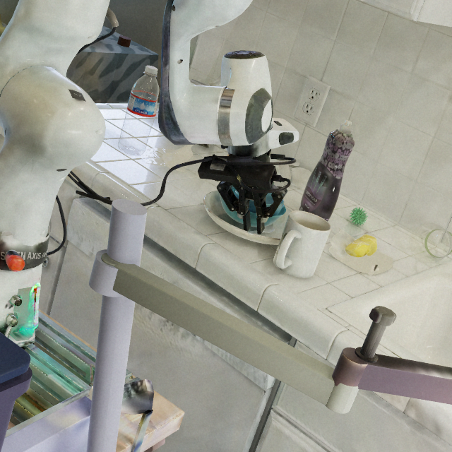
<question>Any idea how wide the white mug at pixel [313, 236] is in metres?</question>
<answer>0.08 m</answer>
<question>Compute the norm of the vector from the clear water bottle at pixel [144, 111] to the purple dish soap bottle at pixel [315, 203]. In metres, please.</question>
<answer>0.43 m</answer>
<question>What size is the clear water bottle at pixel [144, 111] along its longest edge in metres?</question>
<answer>0.19 m</answer>
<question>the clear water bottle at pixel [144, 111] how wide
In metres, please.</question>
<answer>0.07 m</answer>
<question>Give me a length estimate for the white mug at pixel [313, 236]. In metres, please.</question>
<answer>0.13 m</answer>
